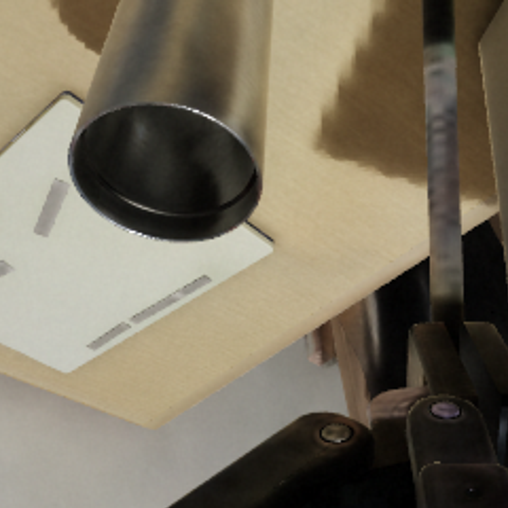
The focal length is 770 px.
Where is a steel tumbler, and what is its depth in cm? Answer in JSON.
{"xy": [153, 113], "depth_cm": 38.5}
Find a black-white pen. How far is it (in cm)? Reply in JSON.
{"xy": [439, 98], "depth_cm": 17.8}
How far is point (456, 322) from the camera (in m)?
0.171
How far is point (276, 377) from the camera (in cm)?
109.1
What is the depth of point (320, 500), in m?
0.120
